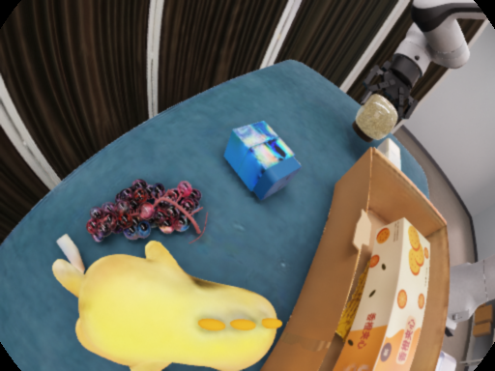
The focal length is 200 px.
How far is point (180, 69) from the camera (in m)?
0.67
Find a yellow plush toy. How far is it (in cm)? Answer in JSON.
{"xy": [126, 294], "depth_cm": 11.6}
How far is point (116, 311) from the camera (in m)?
0.10
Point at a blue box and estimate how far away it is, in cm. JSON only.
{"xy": [257, 165], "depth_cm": 26.1}
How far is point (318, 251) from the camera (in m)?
0.27
